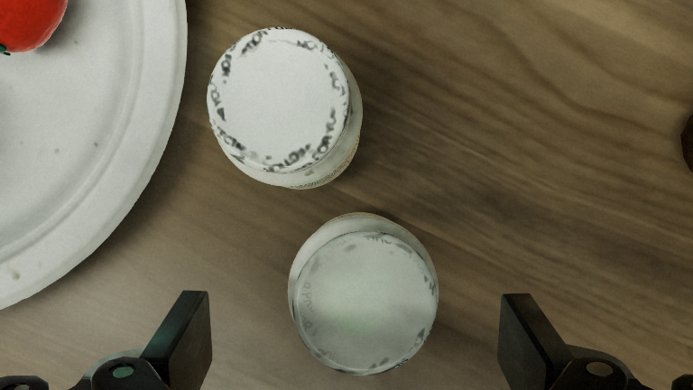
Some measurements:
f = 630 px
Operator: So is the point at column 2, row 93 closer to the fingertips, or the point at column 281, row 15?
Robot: The point at column 281, row 15.
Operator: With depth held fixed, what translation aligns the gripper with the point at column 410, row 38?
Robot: 2.3 centimetres to the right, 7.2 centimetres up.
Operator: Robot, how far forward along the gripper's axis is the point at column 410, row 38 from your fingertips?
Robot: Approximately 9.6 centimetres.
